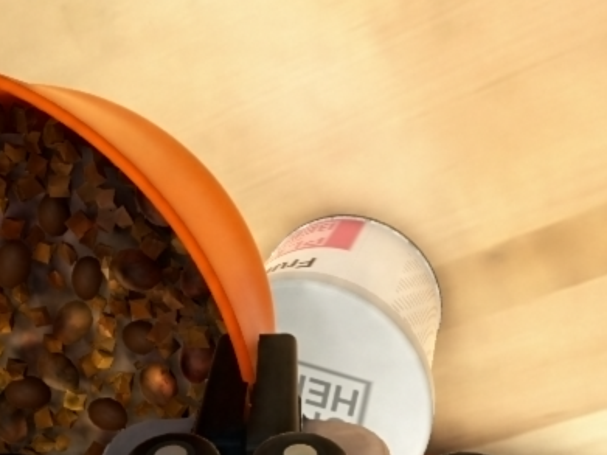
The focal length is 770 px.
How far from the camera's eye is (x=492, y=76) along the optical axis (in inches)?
11.18

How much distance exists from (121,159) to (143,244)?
0.042 meters

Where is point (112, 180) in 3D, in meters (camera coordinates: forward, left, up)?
(0.154, 0.038, 0.009)

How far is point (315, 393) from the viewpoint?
9.24 inches

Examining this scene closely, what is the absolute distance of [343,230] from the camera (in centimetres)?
29.0

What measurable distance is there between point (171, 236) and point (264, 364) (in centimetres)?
3.9

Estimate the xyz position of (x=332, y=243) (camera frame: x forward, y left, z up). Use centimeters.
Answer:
(27.4, -1.0, -0.5)

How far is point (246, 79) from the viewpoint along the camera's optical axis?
1.000 ft

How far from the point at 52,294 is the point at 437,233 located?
0.579 feet

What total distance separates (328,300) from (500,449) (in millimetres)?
141

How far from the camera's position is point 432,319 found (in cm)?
27.9

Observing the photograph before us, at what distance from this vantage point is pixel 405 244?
30.1 cm

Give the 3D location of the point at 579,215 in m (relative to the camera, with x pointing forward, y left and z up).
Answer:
(0.290, -0.104, 0.005)

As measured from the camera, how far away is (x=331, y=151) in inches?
12.00

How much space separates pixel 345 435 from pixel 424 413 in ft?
0.415

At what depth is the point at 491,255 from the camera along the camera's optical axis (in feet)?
0.990

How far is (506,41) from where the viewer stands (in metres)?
0.280
